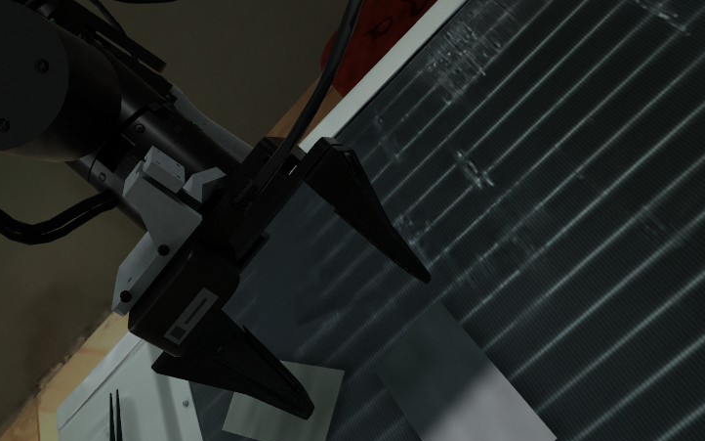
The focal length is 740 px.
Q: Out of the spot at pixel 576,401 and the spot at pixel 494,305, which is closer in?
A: The spot at pixel 576,401
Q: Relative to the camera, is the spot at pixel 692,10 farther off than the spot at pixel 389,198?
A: No
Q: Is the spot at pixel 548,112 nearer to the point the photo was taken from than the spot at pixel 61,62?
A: No
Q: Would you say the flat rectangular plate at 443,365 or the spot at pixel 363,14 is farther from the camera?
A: The spot at pixel 363,14
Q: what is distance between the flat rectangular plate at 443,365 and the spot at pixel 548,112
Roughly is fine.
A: Approximately 15 centimeters
